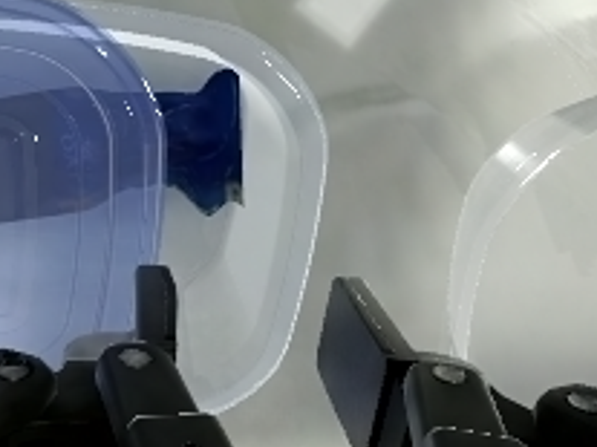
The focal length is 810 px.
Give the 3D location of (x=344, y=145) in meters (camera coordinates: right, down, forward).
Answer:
(0.012, -0.025, 0.279)

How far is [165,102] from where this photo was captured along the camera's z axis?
24.6 centimetres

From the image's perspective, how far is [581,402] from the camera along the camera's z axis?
0.425ft

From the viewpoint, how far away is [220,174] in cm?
25.6

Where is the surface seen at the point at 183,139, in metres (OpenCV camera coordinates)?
(-0.037, -0.025, 0.253)

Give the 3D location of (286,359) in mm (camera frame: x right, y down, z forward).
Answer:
(-6, 51, 308)

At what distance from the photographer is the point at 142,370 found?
11.7cm

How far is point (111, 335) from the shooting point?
136 millimetres

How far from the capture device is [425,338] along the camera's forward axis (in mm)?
312

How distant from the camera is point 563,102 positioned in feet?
0.936

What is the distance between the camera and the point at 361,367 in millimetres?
150

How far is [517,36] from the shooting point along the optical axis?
27.5 cm
